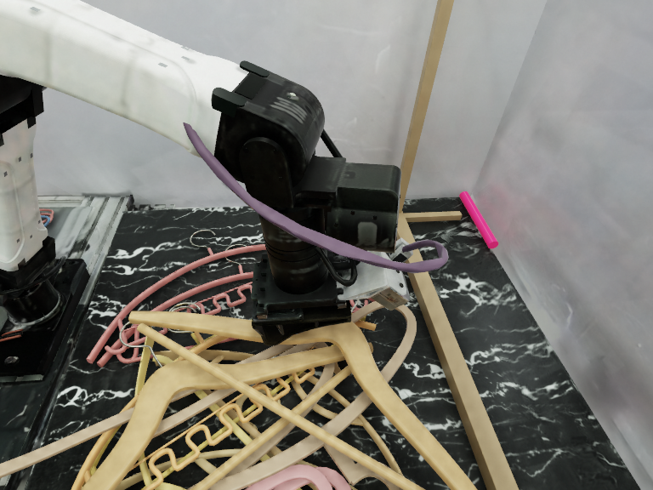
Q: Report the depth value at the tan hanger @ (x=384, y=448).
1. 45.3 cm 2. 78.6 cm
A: 1
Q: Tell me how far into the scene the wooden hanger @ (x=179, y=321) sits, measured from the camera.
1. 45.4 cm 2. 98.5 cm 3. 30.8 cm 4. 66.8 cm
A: 1
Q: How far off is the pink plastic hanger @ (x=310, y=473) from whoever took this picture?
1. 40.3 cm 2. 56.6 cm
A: 1
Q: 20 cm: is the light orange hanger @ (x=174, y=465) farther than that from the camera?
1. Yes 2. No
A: 1
